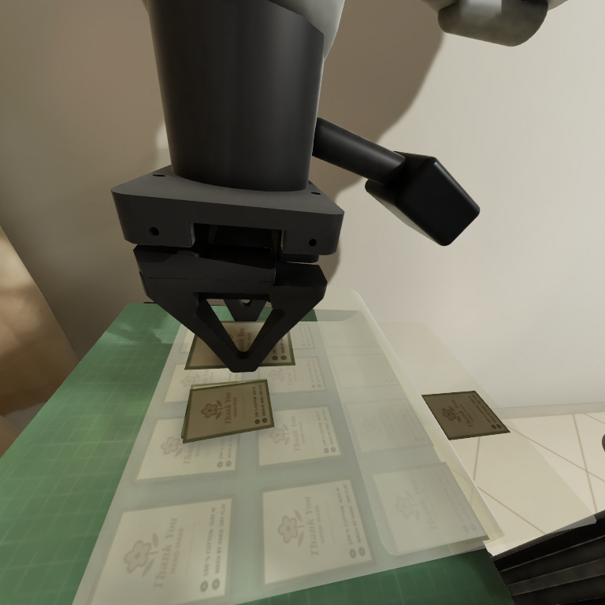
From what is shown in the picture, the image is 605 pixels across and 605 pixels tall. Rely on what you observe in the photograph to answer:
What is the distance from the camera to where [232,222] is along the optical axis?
0.068m

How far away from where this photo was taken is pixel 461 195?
10.6 cm

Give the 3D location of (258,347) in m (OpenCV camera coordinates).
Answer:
(-0.023, 0.024, 0.127)

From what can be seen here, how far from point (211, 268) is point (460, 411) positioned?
25.1 cm

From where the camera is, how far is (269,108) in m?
0.074

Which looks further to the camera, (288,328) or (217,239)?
(217,239)

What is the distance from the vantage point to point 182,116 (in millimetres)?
76

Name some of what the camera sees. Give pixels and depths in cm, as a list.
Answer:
- beige card (245, 407): 19.5 cm

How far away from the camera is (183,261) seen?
7.9 centimetres

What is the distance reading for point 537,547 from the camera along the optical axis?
443 millimetres

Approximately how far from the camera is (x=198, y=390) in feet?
0.666

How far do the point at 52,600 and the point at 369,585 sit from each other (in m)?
0.156

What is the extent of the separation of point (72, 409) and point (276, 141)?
242 mm

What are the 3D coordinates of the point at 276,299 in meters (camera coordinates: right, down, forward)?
(-0.010, -0.001, 0.094)

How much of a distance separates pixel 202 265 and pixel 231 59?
5.8cm

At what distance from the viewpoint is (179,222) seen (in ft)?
0.217

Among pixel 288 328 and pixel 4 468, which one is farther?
pixel 4 468
